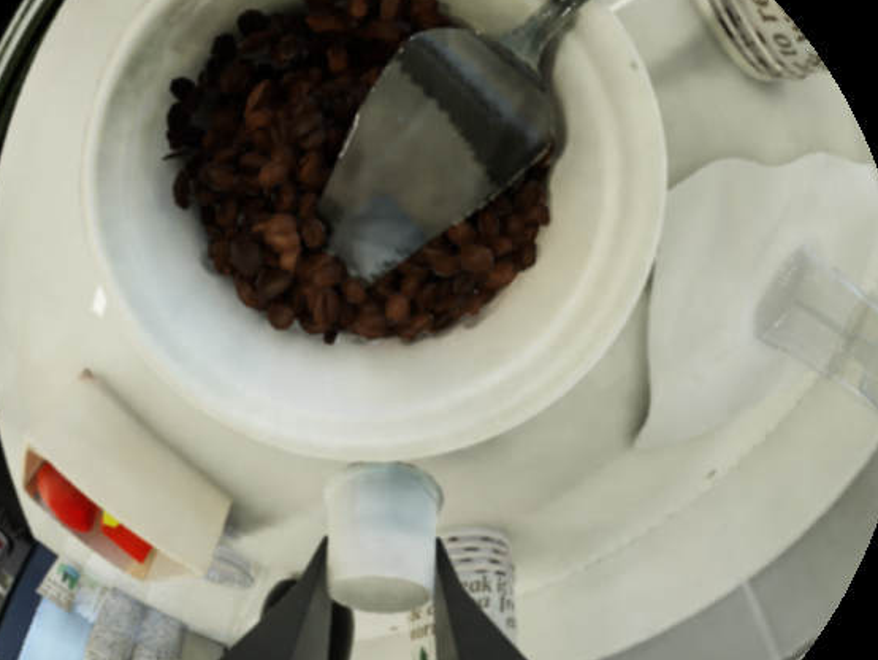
* **the light wooden box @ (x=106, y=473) depth estimate:** 141 millimeters
* **the light wooden box sideways distance from gripper:** left by 157 millimeters
* **finger alignment to the white paper @ (x=726, y=257):** right by 168 millimeters, up by 123 millimeters
